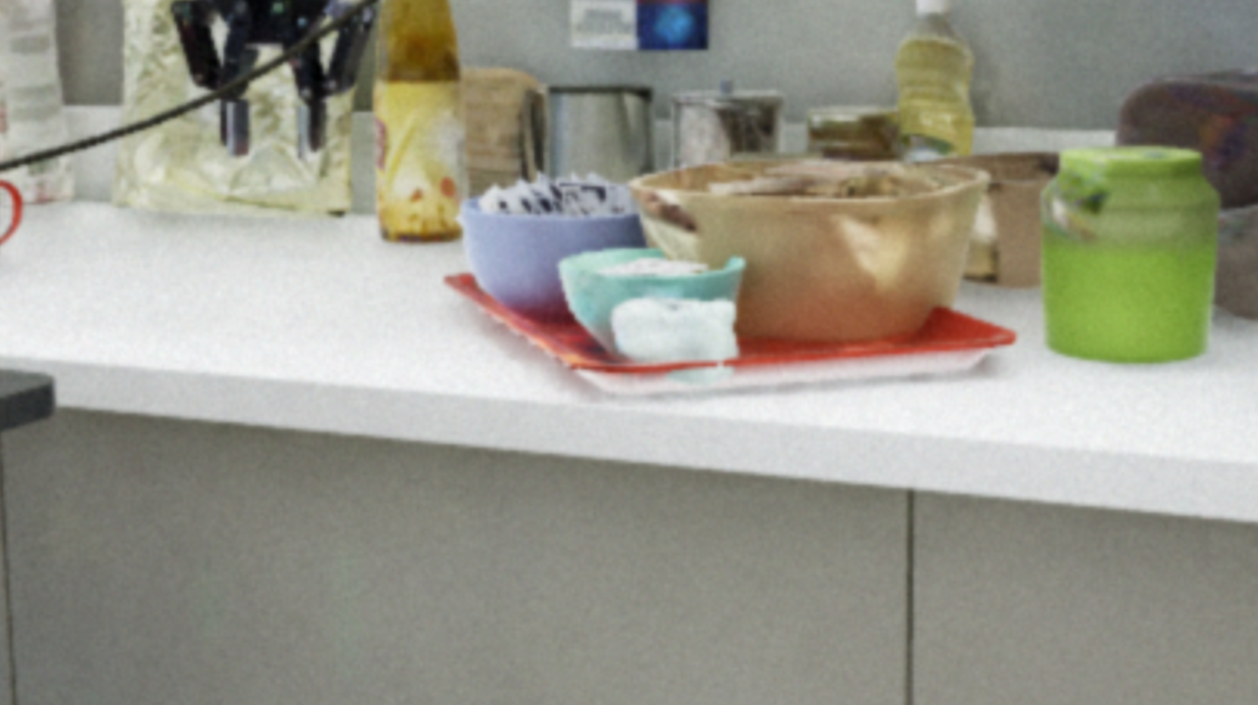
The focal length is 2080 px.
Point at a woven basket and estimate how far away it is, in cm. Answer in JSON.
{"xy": [896, 243], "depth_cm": 122.3}
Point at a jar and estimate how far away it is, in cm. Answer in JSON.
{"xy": [1141, 203], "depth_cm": 118.5}
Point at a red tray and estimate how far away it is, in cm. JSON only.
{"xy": [893, 358], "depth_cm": 117.0}
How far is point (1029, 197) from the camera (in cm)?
139.7
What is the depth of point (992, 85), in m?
1.683
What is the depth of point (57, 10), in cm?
205.3
